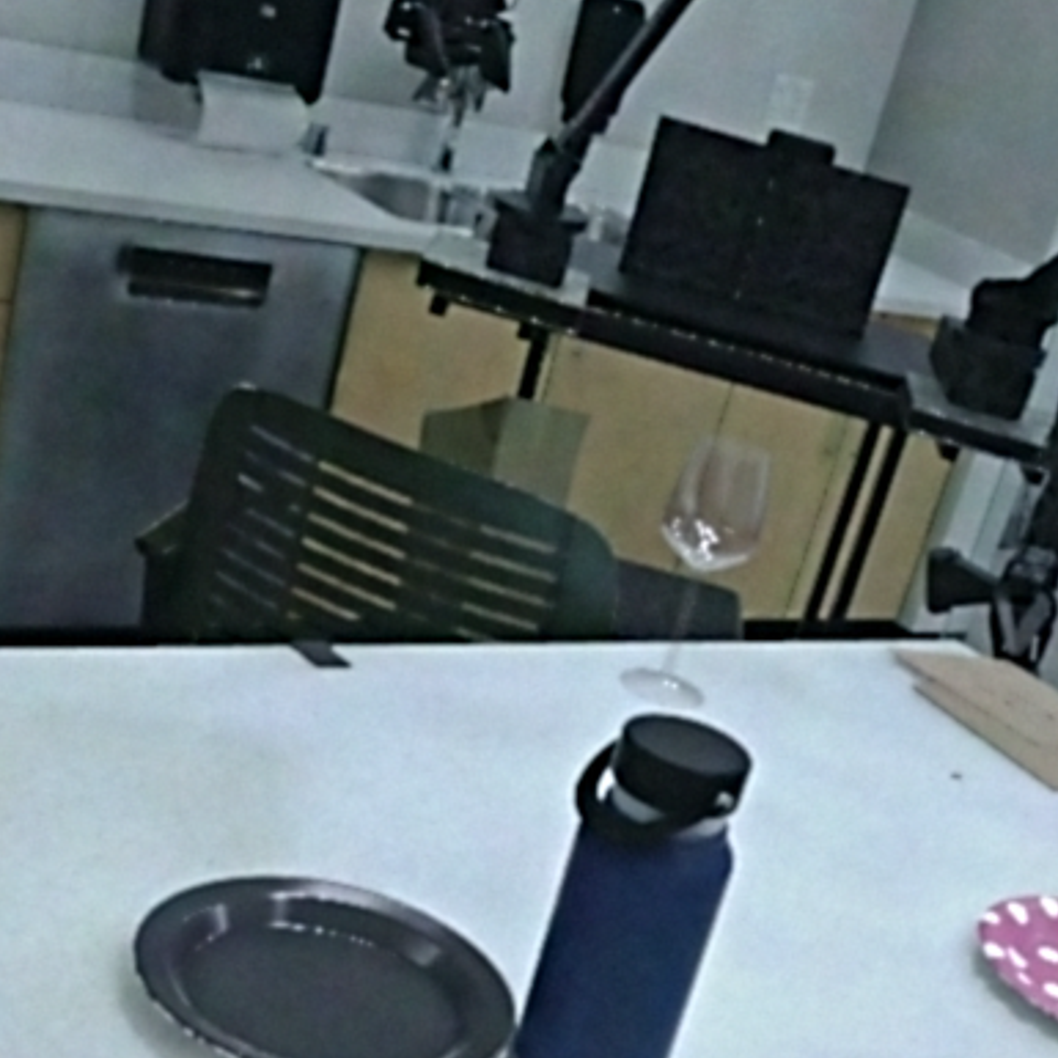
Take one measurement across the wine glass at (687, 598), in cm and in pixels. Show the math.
Physical size ~ 23.4 cm
Edge pixels: (653, 703), (741, 439)
Apparent size = sqrt((741 - 653)**2 + (703 - 439)**2) = 278 px
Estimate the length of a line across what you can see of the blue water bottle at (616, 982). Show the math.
Physical size ~ 8.5 cm
Edge pixels: (539, 958), (689, 1005)
Apparent size = sqrt((689 - 539)**2 + (1005 - 958)**2) = 157 px
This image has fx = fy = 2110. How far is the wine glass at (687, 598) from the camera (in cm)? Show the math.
Distance from the camera = focal length * physical size / apparent size = 2110 * 23.4 / 278 = 177.6 cm
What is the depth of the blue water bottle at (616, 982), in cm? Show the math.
Distance from the camera = focal length * physical size / apparent size = 2110 * 8.5 / 157 = 114.2 cm
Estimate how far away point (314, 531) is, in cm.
199.7
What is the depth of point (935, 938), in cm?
154.3
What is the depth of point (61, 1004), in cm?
117.1
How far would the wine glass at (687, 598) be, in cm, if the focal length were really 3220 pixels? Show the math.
Distance from the camera = focal length * physical size / apparent size = 3220 * 23.4 / 278 = 271.0 cm
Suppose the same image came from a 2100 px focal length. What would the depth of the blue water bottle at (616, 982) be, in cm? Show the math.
Distance from the camera = focal length * physical size / apparent size = 2100 * 8.5 / 157 = 113.7 cm
